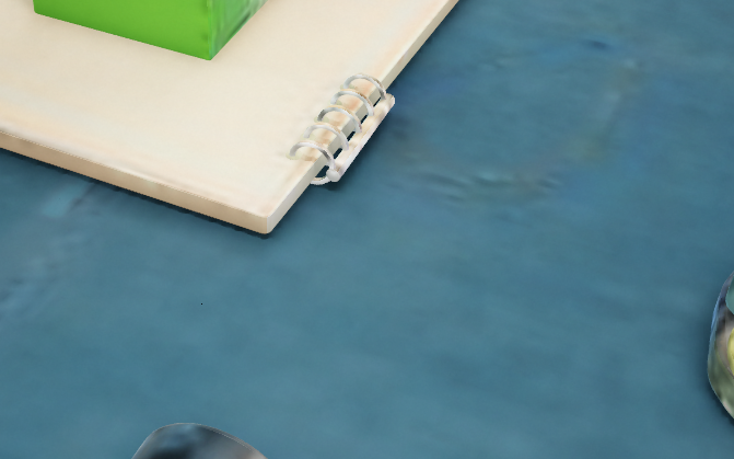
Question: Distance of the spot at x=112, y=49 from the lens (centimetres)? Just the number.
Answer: 36.5

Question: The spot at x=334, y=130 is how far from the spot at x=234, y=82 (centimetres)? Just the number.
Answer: 4.1

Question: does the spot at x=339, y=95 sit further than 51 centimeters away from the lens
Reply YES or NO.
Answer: NO.

